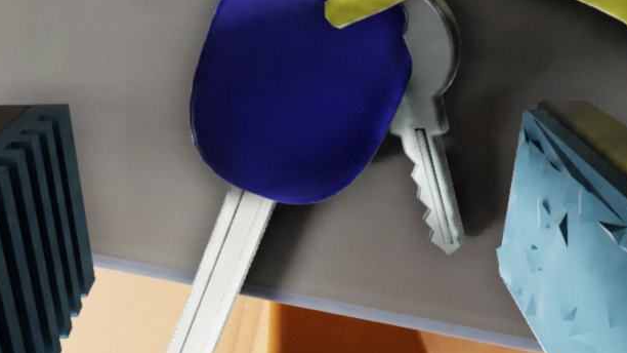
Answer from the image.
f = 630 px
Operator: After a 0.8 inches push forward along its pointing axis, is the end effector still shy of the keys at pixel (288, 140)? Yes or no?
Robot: no
